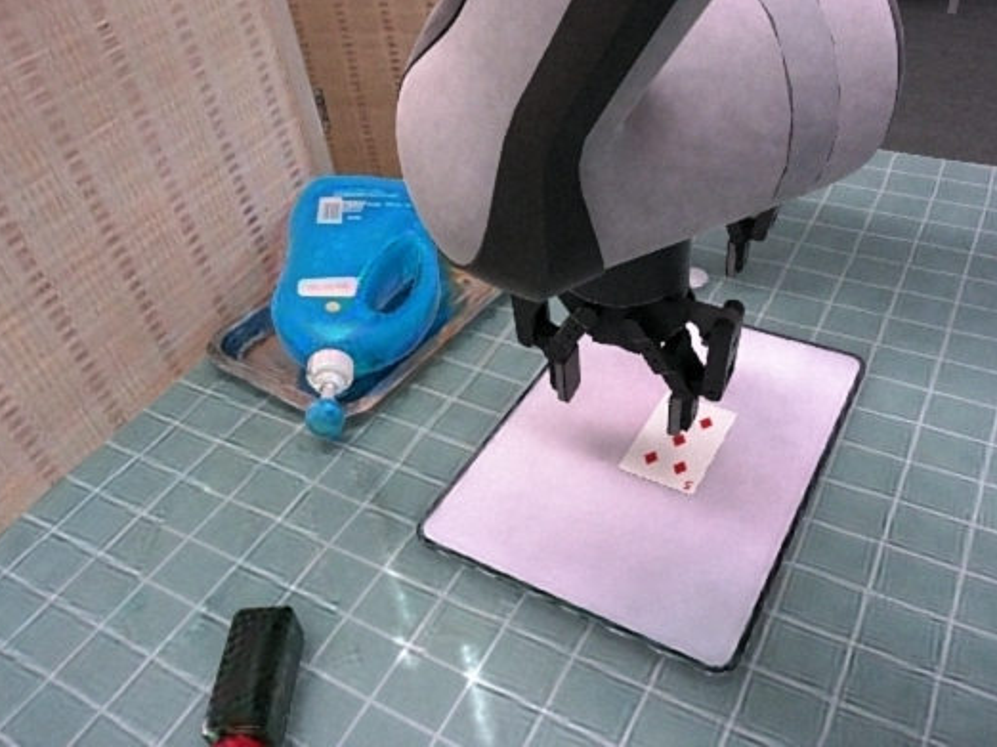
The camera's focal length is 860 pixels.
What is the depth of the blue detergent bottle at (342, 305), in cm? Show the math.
Actual span ~ 12.8 cm
Edge pixels: (275, 291), (431, 324)
Span in the image = sqrt((431 - 275)**2 + (324 - 291)**2) = 159 px
Depth = focal length * actual span / span in the image = 860 * 12.8 / 159 = 69.2 cm
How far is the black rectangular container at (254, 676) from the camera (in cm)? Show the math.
Actual span ~ 4.5 cm
Edge pixels: (218, 669), (295, 686)
Span in the image = sqrt((295 - 218)**2 + (686 - 669)**2) = 79 px
Depth = focal length * actual span / span in the image = 860 * 4.5 / 79 = 49.0 cm
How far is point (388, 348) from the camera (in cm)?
68.4
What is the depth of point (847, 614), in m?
0.511
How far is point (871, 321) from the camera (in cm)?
70.6
